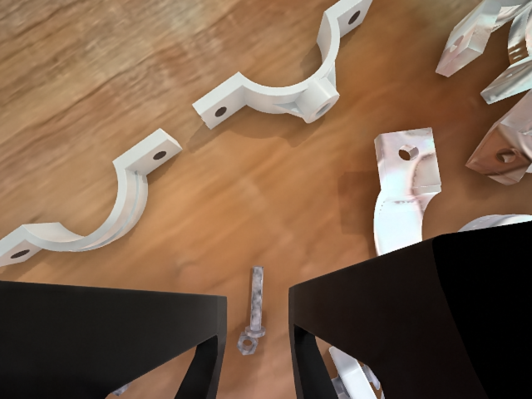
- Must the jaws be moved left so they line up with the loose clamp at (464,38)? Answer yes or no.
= no
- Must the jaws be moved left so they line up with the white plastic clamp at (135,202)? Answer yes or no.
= yes
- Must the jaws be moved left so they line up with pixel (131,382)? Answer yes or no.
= yes
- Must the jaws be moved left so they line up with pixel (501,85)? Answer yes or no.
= no
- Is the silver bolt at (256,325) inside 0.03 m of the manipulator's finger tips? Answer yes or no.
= yes
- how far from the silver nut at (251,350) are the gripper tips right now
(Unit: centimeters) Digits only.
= 2.9
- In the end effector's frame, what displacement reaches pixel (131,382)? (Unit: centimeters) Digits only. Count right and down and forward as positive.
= (-5.4, 3.8, 2.1)
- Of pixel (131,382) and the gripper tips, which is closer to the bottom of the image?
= pixel (131,382)
